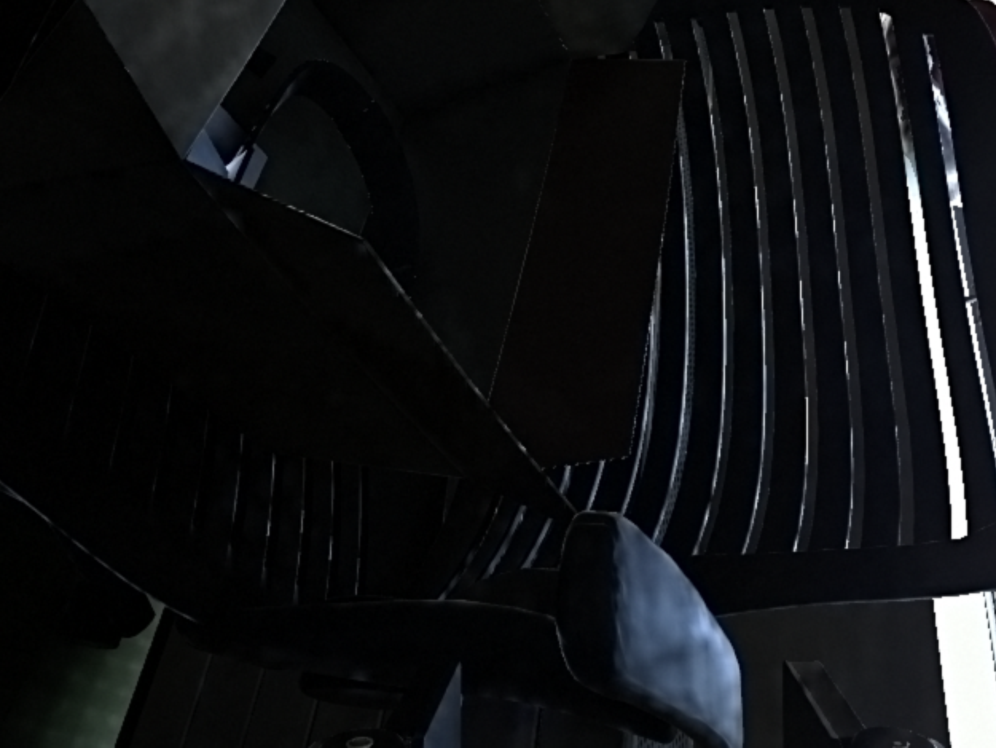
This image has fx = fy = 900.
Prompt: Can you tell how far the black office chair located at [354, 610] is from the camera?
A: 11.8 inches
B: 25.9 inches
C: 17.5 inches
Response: C

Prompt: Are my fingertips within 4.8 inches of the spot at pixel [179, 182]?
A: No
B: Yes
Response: A

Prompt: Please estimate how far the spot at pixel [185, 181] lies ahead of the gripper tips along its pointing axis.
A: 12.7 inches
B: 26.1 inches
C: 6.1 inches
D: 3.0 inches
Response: C

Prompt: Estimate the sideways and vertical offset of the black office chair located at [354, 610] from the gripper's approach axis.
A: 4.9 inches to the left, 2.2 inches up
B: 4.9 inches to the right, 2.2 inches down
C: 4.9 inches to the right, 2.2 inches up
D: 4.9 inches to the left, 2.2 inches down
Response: D

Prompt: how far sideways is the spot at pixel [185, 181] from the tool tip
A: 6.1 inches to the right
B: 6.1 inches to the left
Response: B

